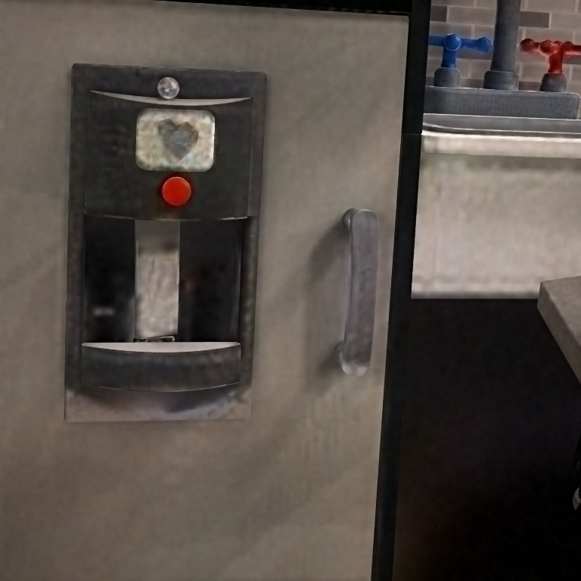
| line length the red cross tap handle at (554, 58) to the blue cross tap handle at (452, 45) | 9.9 centimeters |
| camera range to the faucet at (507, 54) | 100.0 centimeters |
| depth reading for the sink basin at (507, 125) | 98.5 centimeters |
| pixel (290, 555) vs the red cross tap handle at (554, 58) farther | The red cross tap handle at (554, 58) |
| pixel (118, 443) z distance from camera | 76.8 centimeters |
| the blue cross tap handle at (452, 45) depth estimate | 96.7 centimeters |
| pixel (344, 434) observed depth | 80.3 centimeters |
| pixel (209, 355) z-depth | 75.0 centimeters |
